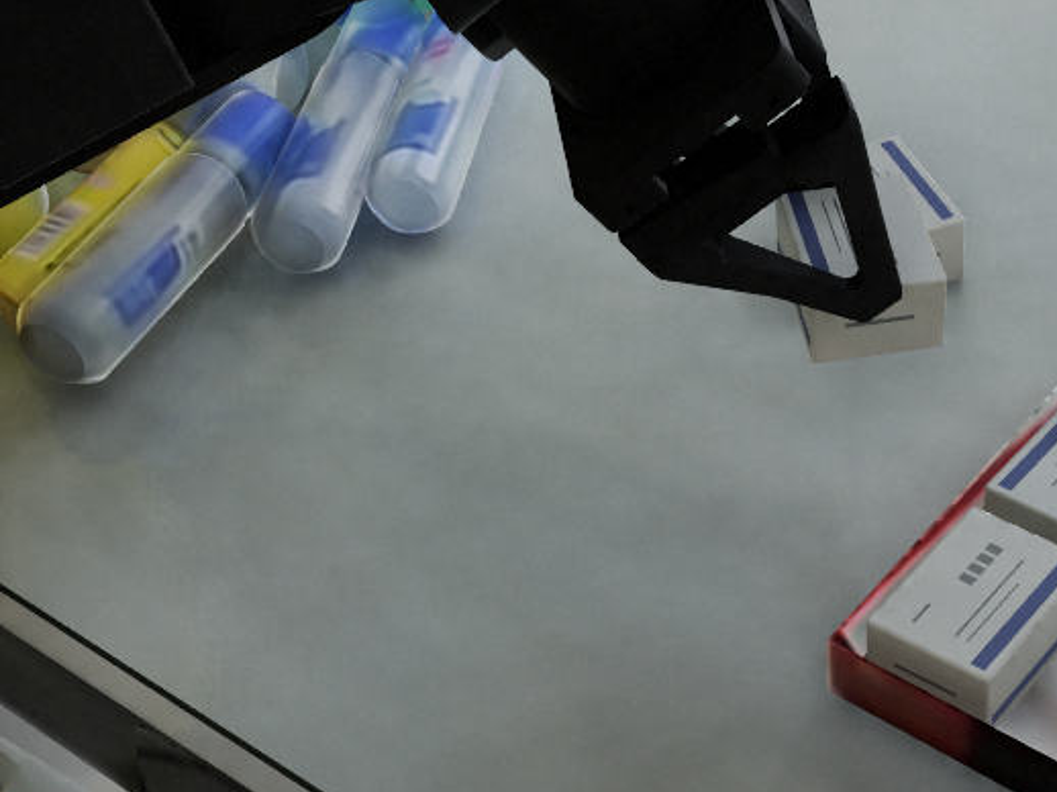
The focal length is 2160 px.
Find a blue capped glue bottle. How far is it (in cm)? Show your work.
Location: (96, 309)
Endpoints: (124, 200), (199, 275)
Span in pixels = √((199 − 124)² + (275 − 200)²) = 106 px
Actual span ≈ 3.4 cm
Distance = focal length × actual span ÷ span in pixels = 2160 × 3.4 ÷ 106 = 69.3 cm
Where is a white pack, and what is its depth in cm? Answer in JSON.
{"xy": [845, 341], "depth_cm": 61.2}
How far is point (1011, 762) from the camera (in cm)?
56.0
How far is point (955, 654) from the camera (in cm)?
56.8
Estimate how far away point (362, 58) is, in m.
0.772
